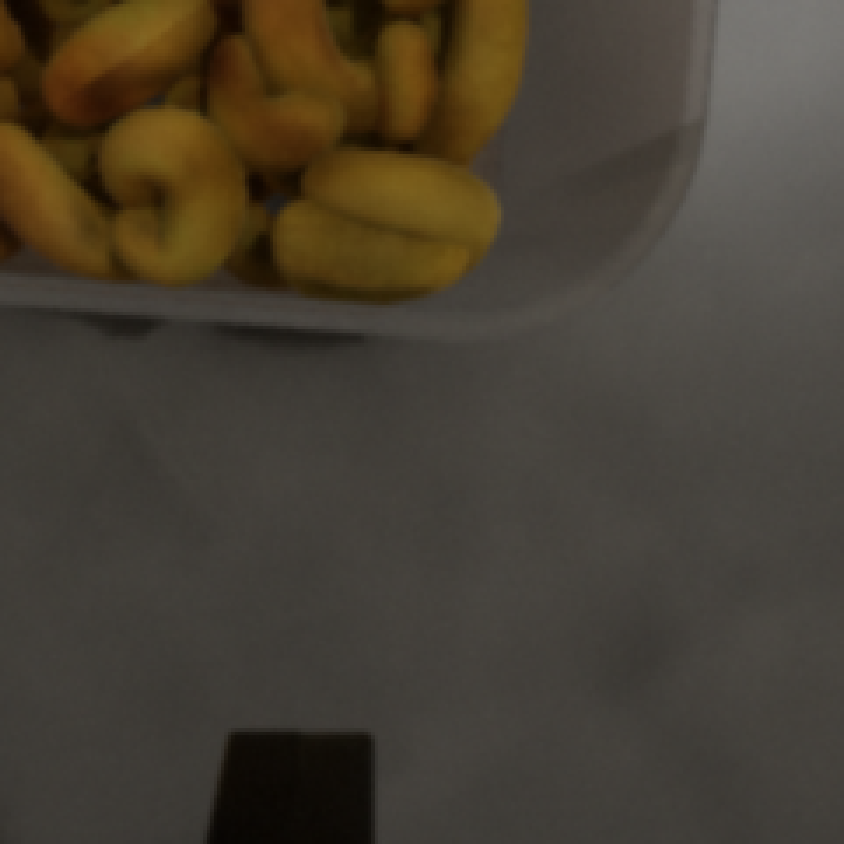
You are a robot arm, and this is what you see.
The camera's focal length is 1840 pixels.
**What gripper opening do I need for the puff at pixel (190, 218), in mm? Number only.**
21

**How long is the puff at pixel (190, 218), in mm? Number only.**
30

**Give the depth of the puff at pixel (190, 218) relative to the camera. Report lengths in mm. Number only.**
292

